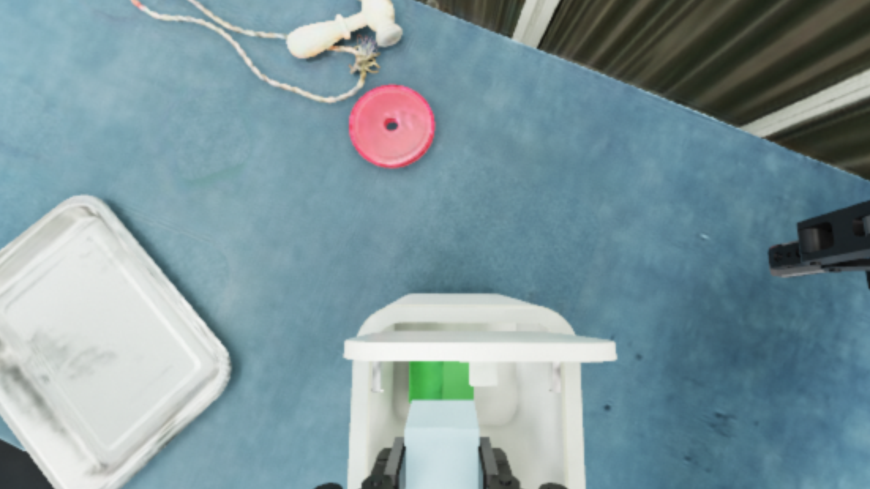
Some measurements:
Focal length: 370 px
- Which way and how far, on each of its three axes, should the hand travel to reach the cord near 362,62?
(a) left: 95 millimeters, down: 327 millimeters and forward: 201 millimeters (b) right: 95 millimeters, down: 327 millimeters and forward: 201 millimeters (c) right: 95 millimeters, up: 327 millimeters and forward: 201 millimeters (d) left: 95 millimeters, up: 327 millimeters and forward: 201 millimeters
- (d) left: 95 millimeters, up: 327 millimeters and forward: 201 millimeters
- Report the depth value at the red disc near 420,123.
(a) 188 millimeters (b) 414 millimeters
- (b) 414 millimeters
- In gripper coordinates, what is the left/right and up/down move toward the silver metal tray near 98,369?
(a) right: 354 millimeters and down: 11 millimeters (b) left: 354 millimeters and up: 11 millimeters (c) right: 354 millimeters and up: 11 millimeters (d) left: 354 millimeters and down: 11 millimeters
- (d) left: 354 millimeters and down: 11 millimeters
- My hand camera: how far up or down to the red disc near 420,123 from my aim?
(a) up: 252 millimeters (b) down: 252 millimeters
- (a) up: 252 millimeters
